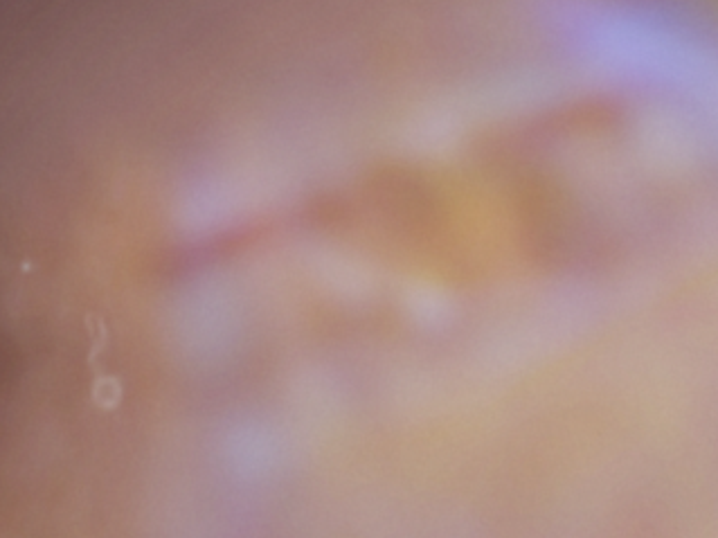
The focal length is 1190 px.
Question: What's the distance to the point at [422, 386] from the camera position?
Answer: 0.911 m

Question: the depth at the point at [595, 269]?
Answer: 0.933 m

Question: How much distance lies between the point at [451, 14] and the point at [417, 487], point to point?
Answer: 0.382 m

